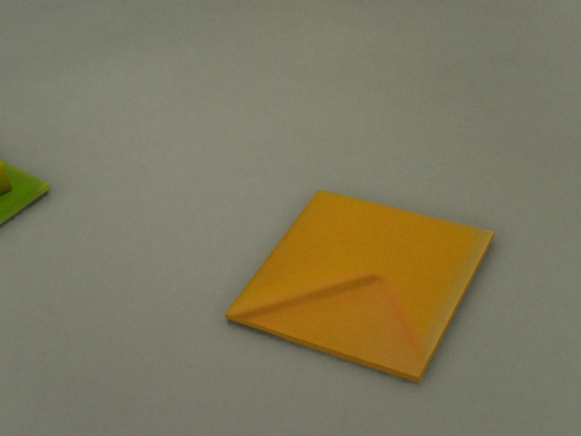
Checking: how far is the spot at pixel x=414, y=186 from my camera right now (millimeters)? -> 384 mm
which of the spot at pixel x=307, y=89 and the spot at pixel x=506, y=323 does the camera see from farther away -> the spot at pixel x=307, y=89
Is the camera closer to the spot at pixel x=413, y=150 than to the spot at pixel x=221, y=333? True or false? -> false
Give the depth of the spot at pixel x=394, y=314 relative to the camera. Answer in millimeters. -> 327 mm
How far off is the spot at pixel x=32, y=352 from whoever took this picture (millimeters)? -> 328 mm
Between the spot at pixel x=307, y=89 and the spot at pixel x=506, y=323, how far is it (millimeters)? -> 170 mm
